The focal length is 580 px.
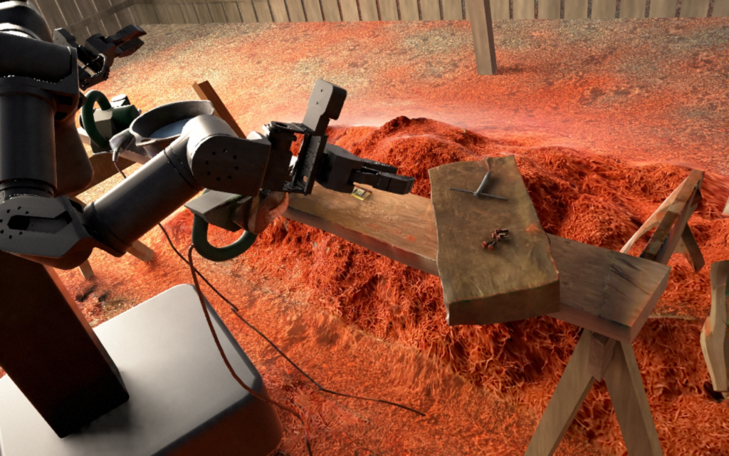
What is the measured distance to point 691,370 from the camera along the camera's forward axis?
150.8 cm

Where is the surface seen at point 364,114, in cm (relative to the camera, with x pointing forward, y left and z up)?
(293.9, 0.2, 57.2)

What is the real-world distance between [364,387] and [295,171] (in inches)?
42.81

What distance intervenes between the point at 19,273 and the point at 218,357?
537 mm

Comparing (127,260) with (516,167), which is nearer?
(516,167)

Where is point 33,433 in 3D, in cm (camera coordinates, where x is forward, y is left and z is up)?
(145.2, 82.3, -51.1)

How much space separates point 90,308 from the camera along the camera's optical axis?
2318mm

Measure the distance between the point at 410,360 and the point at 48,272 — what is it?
3.358 ft

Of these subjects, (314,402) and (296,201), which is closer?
(296,201)

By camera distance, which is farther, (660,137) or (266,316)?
(660,137)

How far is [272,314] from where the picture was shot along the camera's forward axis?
83.93 inches

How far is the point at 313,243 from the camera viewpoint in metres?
2.226

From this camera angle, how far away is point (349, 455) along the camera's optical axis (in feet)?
5.316

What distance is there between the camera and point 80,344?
1.344 metres

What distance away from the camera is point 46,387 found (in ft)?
4.406

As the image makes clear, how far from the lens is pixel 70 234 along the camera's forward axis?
72.9 centimetres

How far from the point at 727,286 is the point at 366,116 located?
6.200ft
